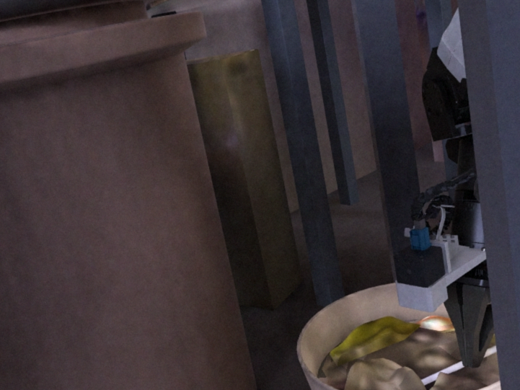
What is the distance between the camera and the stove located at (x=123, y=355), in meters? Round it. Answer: about 0.61 m
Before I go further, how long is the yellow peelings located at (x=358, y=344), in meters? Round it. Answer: about 0.09 m
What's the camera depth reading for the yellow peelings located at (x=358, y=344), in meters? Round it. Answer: about 0.63 m
